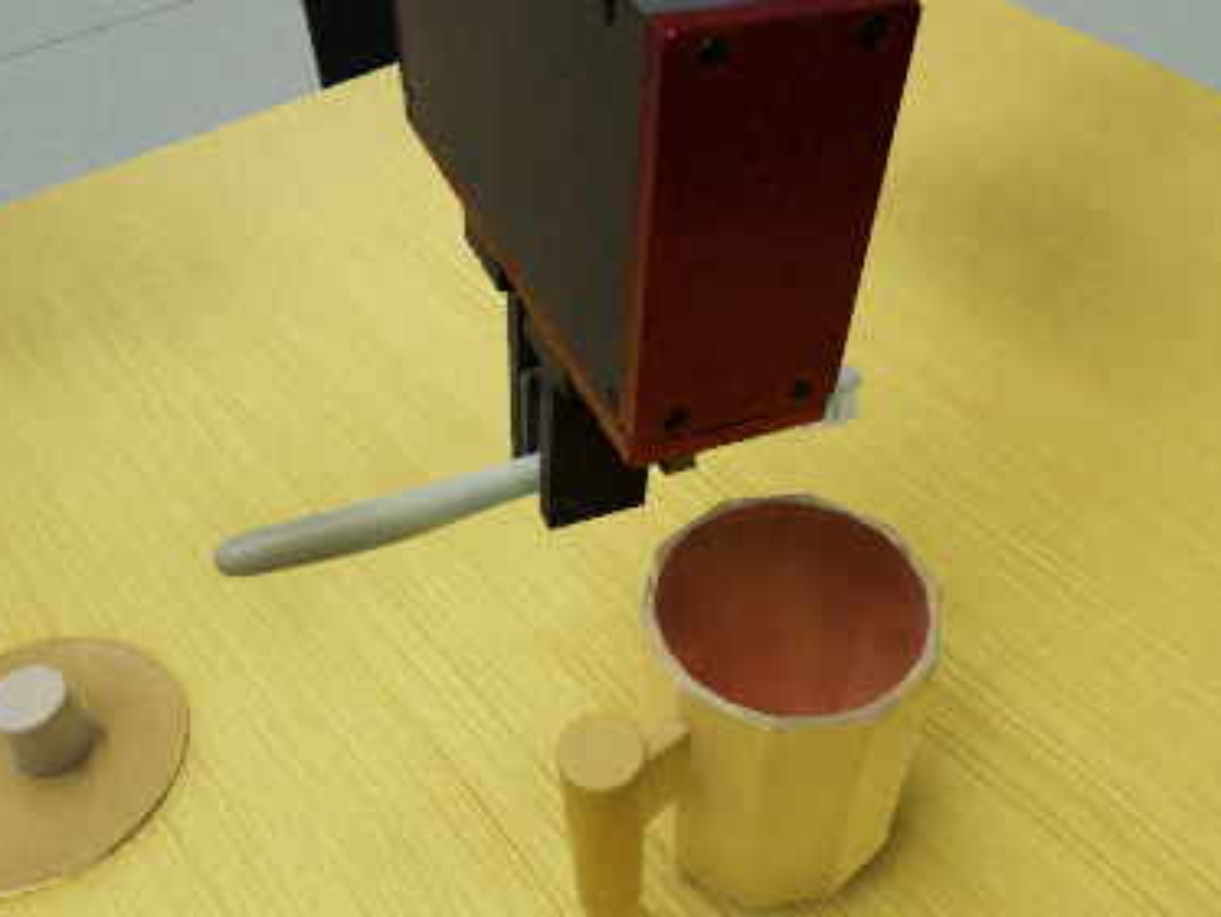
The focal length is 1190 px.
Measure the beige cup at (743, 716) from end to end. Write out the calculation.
Physical size ≈ 12.1 cm
Edge pixels: (695, 877), (810, 494)
Size in the image = √((810 − 695)² + (877 − 494)²) = 400 px
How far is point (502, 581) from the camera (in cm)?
45.3
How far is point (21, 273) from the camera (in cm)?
58.8
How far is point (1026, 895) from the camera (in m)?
0.366
